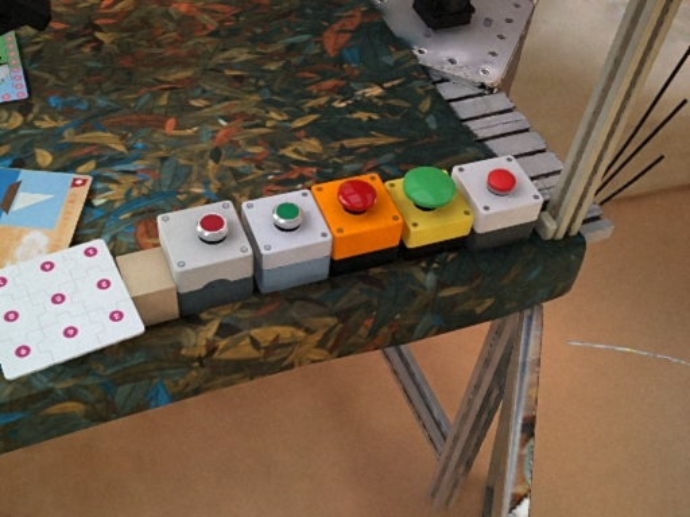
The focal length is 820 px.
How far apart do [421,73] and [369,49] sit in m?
0.08

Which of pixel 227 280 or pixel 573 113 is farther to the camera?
pixel 573 113

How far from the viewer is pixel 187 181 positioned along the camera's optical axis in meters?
0.92

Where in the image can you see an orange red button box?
(352,224)

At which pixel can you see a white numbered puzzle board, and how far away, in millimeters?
[73,321], 720 millimeters

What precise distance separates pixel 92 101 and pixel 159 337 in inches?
14.21

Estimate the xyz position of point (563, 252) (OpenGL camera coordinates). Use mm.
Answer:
(241, 7, -906)

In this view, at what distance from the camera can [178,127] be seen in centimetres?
97.3

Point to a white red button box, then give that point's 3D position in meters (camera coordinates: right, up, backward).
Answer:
[499,191], at (0.160, 0.069, -0.855)

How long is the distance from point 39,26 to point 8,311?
1.139 feet

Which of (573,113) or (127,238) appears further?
(573,113)

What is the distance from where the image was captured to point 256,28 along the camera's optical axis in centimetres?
111.7

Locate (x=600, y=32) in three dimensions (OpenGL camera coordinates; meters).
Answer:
(0.495, 0.438, -1.596)

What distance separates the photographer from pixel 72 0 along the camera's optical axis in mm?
1120

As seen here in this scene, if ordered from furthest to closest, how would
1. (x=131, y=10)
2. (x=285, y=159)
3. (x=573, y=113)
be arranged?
(x=573, y=113) → (x=131, y=10) → (x=285, y=159)

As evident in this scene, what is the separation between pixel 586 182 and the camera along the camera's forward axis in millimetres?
862

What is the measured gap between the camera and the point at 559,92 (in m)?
1.68

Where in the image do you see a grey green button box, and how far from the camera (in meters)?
[294,220], 0.789 meters

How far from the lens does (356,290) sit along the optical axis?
0.84 meters

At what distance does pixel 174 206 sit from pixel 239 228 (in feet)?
0.44

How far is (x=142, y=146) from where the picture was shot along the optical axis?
947mm

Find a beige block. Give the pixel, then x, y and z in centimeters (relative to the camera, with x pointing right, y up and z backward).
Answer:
(150,302), at (-18.0, -4.1, -76.2)
